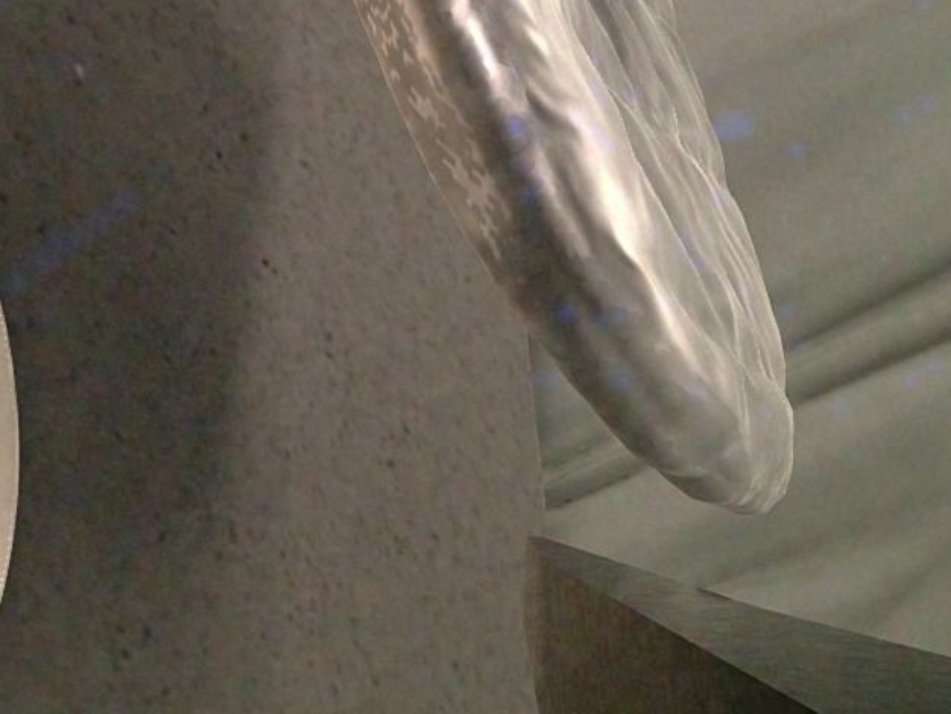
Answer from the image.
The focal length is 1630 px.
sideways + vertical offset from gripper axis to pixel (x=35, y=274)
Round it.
6 centimeters left and 4 centimeters down
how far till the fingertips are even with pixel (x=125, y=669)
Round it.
17 centimeters
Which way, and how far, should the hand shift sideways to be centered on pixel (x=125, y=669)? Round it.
4 centimeters left
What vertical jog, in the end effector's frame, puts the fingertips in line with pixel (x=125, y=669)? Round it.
12 centimeters down
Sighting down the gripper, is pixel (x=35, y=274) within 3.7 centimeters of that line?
No
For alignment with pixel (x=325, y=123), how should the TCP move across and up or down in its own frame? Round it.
1 centimeter right, 5 centimeters down
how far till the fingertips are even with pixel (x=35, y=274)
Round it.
21 centimeters
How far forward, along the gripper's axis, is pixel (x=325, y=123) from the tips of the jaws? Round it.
37 centimeters
